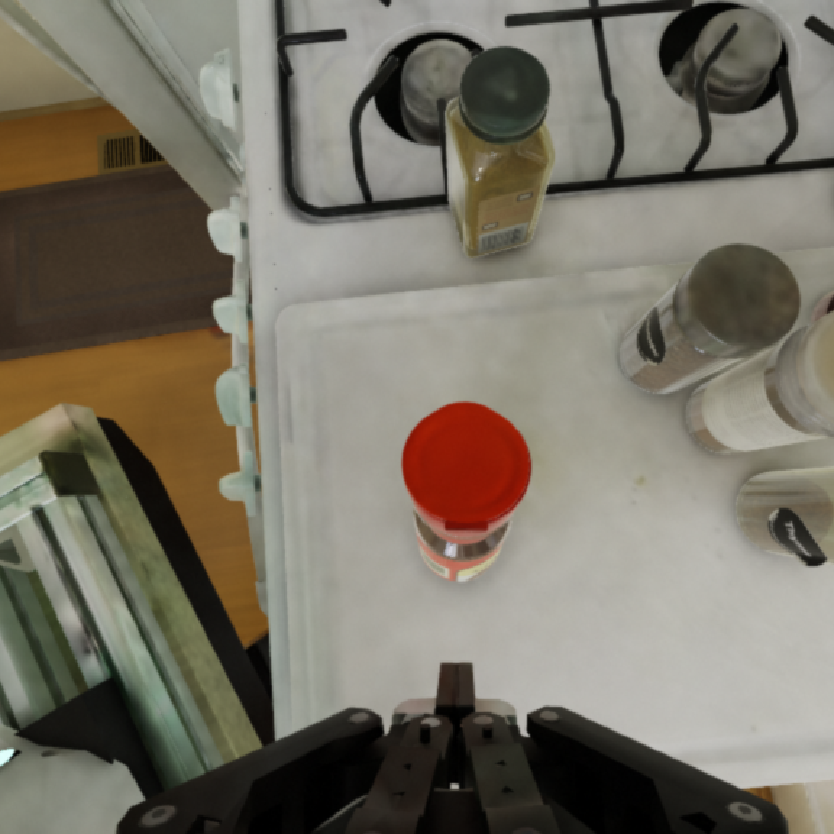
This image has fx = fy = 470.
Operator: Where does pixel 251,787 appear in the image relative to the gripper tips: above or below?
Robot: Pixel 251,787 appears below the gripper tips in the image.
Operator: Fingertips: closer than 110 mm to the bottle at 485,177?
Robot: No.
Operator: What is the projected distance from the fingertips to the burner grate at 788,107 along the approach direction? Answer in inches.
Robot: 3.9 in in the pointing direction.
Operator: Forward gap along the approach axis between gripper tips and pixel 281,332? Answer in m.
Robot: 0.091 m forward.
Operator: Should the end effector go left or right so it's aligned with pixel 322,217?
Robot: Should be left.
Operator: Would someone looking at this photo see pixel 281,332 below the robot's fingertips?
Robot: No.
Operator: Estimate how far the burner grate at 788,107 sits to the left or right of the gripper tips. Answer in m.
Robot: 0.218 m right to line up with the burner grate at 788,107.
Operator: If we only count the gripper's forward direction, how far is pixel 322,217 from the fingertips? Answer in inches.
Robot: Pixel 322,217 is 5.4 in ahead.
